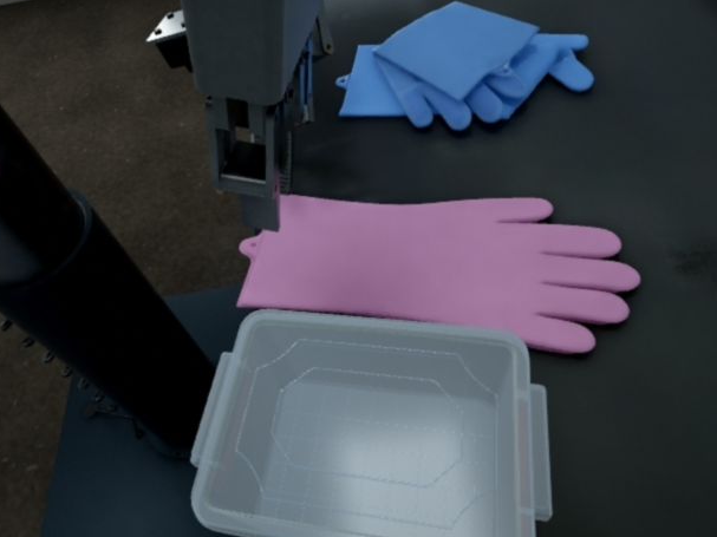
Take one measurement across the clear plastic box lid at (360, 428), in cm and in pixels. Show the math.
True span ≈ 20.3 cm
Edge pixels: (208, 401), (546, 461)
Span in pixels = √((546 - 208)² + (461 - 401)²) = 343 px
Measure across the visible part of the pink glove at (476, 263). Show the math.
True span ≈ 32.9 cm
Edge pixels: (262, 233), (636, 286)
Span in pixels = √((636 - 262)² + (286 - 233)²) = 378 px
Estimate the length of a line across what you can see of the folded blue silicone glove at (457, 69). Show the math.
True span ≈ 16.7 cm
Edge pixels: (400, 102), (535, 26)
Span in pixels = √((535 - 400)² + (102 - 26)²) = 155 px
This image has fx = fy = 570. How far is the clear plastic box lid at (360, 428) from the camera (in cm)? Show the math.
Depth = focal length · true span / span in pixels = 570 · 20.3 / 343 = 33.7 cm
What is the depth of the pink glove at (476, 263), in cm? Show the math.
Depth = focal length · true span / span in pixels = 570 · 32.9 / 378 = 49.6 cm
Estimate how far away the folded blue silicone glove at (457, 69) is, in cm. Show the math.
Depth = focal length · true span / span in pixels = 570 · 16.7 / 155 = 61.4 cm
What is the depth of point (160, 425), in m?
0.93
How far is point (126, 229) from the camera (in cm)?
173.3
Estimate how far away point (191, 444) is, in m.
1.02
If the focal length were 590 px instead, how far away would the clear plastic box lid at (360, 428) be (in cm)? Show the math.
Depth = focal length · true span / span in pixels = 590 · 20.3 / 343 = 34.9 cm
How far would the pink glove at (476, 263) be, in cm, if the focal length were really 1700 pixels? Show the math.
Depth = focal length · true span / span in pixels = 1700 · 32.9 / 378 = 148.0 cm
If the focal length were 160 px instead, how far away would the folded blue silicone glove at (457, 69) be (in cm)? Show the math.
Depth = focal length · true span / span in pixels = 160 · 16.7 / 155 = 17.2 cm
